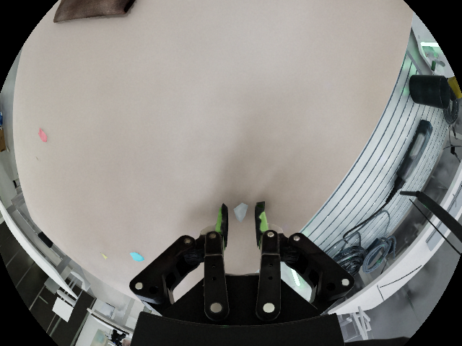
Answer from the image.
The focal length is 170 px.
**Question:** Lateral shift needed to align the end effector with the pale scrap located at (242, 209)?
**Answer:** 0.1 centimetres right

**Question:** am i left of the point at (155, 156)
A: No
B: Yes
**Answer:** A

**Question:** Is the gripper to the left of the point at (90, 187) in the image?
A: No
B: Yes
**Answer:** A

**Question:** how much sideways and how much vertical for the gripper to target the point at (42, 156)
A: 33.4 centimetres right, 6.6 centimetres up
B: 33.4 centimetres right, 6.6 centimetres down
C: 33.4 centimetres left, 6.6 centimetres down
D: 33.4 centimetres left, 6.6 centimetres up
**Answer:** D

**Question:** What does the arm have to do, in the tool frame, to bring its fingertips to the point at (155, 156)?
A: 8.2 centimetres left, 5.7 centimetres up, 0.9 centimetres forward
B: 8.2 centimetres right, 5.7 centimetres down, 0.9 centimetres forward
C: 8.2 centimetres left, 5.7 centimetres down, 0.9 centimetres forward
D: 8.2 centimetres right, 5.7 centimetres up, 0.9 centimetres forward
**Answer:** A

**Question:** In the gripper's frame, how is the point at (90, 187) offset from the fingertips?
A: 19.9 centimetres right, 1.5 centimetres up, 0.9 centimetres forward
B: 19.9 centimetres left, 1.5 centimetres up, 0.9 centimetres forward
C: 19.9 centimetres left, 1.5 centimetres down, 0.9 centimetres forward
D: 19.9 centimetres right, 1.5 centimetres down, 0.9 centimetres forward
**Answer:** B

